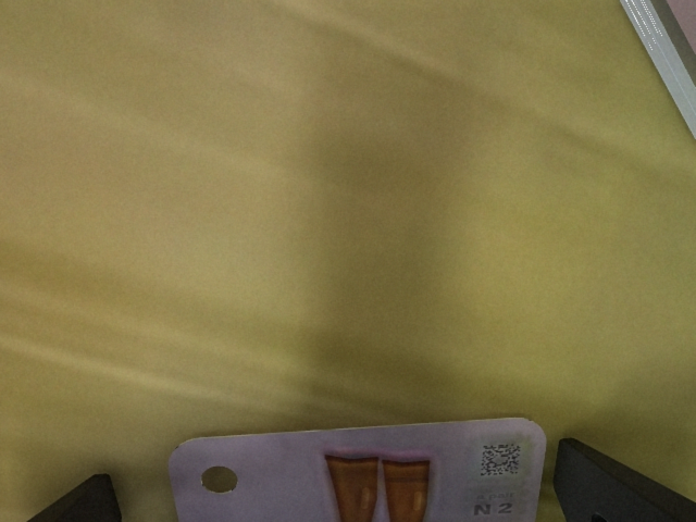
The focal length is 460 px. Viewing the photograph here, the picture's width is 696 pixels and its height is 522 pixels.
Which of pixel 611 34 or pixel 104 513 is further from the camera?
pixel 104 513

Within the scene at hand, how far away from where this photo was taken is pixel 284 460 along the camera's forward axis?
96mm

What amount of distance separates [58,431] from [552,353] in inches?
4.00

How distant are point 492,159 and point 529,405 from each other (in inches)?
2.10

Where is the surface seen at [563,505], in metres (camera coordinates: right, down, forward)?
(0.047, 0.053, 0.101)

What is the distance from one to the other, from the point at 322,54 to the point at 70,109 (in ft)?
0.13

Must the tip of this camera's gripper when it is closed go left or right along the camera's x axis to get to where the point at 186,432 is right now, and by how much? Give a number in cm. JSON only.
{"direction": "left", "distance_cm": 3.2}

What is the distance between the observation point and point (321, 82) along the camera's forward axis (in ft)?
0.24

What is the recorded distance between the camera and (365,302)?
88 mm

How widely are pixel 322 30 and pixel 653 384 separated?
9.6cm

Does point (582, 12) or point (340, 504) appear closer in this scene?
point (582, 12)

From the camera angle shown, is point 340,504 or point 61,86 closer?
point 61,86

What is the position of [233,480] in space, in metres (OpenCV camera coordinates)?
(-0.025, 0.048, 0.101)

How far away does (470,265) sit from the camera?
0.09 metres

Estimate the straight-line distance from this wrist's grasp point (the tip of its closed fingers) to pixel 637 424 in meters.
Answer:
0.07

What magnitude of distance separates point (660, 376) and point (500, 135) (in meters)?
0.06

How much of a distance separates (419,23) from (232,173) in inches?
1.51

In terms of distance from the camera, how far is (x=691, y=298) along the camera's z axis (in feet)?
0.30

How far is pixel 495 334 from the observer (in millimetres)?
92

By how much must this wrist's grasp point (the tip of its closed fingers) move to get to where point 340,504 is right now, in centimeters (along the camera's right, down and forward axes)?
(0.0, 0.5, -0.1)

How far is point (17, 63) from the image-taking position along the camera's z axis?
71 millimetres

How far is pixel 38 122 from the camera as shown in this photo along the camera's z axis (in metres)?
0.07

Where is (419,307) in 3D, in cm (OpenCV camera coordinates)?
(1.4, 0.9, 8.9)

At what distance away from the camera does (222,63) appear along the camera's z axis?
0.07m
